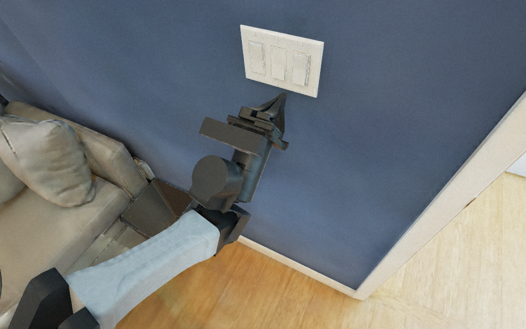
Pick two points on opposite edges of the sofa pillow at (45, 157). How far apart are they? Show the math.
Actual size: about 30.7 cm
Edges: (41, 196), (50, 119)
Size in the image = sqrt((50 - 41)^2 + (196 - 119)^2) = 78 px
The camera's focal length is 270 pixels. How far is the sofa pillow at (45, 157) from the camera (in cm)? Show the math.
Distance = focal length * actual size / size in the image = 270 * 30.7 / 78 = 106.3 cm
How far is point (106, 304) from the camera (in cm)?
27.5
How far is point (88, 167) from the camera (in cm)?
119.6
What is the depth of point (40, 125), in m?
1.09
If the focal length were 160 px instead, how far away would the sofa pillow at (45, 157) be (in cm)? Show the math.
Distance = focal length * actual size / size in the image = 160 * 30.7 / 78 = 63.0 cm
